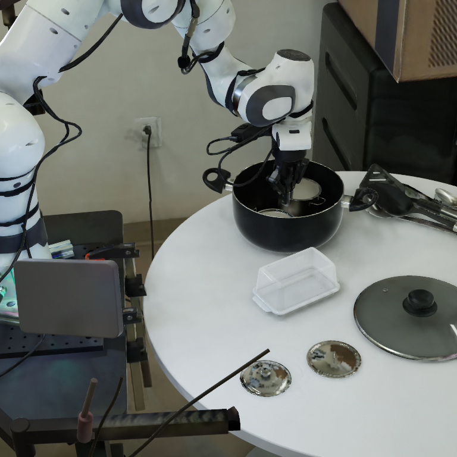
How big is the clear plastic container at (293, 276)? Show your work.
Actual size ≈ 16.0 cm
Edges: (258, 294), (334, 263)
Apparent size = √((334 − 258)² + (294 − 263)²) = 82 px
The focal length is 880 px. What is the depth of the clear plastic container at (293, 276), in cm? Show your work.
Depth = focal length × actual size ÷ apparent size = 880 × 16.0 ÷ 82 = 171.7 cm
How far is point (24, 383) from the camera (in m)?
1.49
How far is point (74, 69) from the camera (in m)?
2.81
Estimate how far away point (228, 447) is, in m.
2.40
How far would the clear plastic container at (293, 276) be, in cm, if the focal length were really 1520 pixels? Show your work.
Depth = focal length × actual size ÷ apparent size = 1520 × 16.0 ÷ 82 = 296.6 cm
